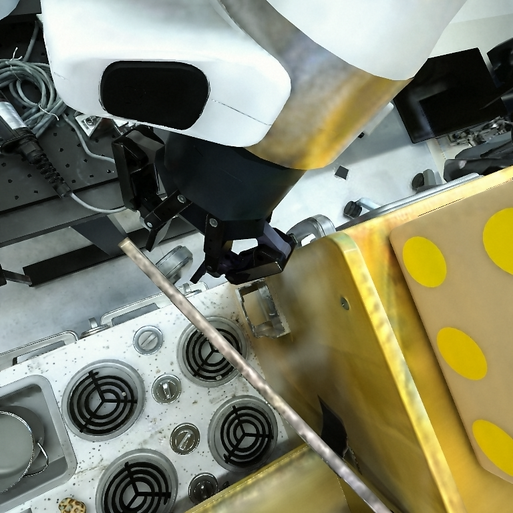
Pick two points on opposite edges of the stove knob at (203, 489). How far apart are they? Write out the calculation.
Real span ≈ 3.6 cm
Opposite edges: (193, 494), (212, 485)
Span in pixels = √((212 − 193)² + (494 − 485)²) = 21 px
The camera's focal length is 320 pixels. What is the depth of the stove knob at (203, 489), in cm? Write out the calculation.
Depth = focal length × real span ÷ span in pixels = 320 × 3.6 ÷ 21 = 54.9 cm
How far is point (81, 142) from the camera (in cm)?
47.0
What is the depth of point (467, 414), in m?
0.215
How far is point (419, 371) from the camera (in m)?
0.227
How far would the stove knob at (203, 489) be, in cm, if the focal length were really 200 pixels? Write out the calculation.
Depth = focal length × real span ÷ span in pixels = 200 × 3.6 ÷ 21 = 34.3 cm
